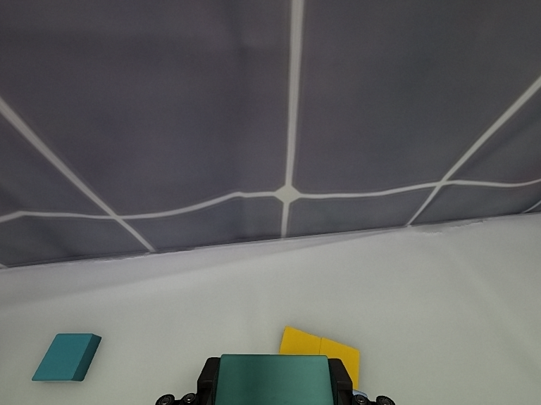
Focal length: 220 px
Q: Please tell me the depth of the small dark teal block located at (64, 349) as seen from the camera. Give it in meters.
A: roughly 0.175 m
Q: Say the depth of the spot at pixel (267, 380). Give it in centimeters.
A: roughly 11.6 cm
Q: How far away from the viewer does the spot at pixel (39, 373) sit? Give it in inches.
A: roughly 6.5 in
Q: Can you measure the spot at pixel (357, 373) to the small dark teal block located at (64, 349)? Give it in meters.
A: roughly 0.230 m
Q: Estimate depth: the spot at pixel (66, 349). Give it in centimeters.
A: roughly 17.5 cm
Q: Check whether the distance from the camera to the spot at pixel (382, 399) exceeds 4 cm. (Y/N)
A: Y
